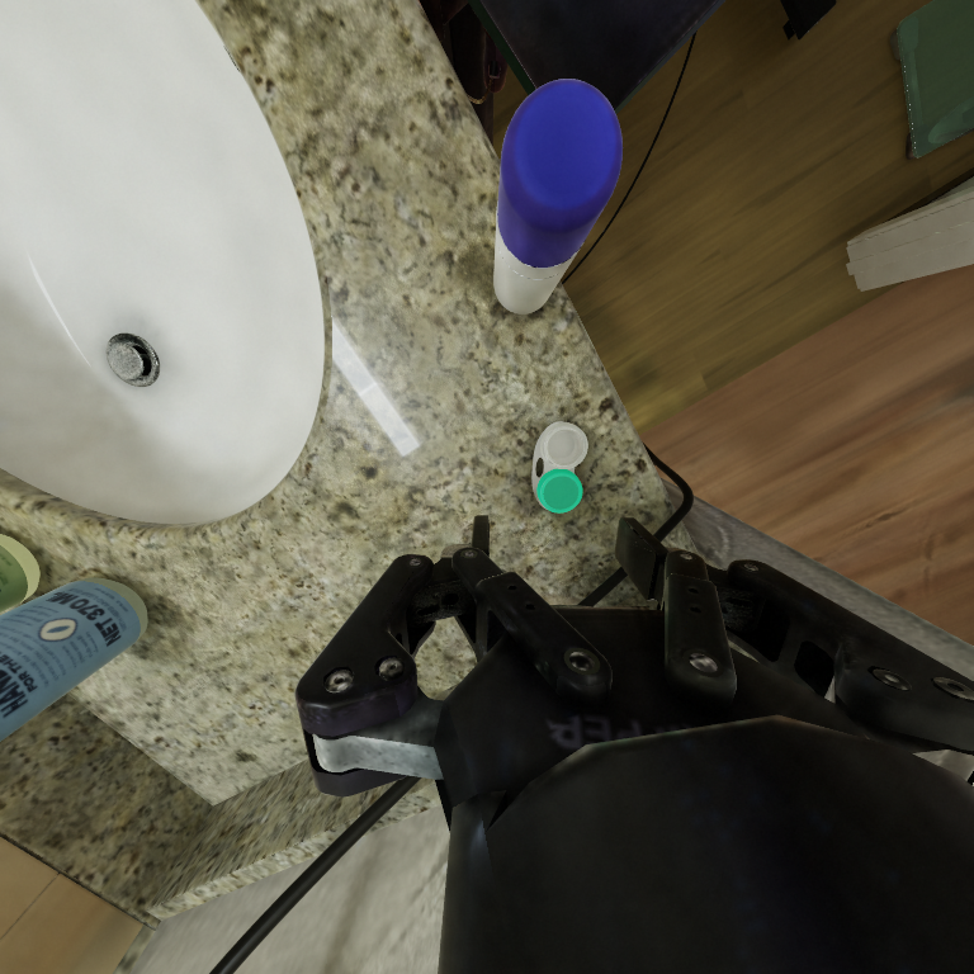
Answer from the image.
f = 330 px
Aligning with the blue soap bottle at pixel (55, 644). Lateral correction? Vertical correction? (Unit: m)
0.316 m left and 0.093 m down
Aligning with the white bottle at pixel (518, 284). Lateral correction? Vertical correction? (Unit: m)
0.018 m left and 0.115 m up
Aligning with pixel (523, 373). Lateral correction? Vertical correction? (Unit: m)
0.009 m left and 0.077 m up
Aligning with pixel (168, 99). Lateral correction? Vertical correction? (Unit: m)
0.287 m left and 0.284 m up
Is pixel (369, 500) on the left or right of the gripper as seen in the photo?
Left
How far must the jaws travel forward to reach the level of the blue soap bottle at pixel (55, 644)? (Unit: m)
0.017 m
What's the along-axis gap between the gripper tips and the white bottle at pixel (518, 284)? (Unit: m)
0.021 m
Does the TCP fall short of pixel (168, 99) after 0.4 m along its heading? Write 1 for yes and 0 for no.
0
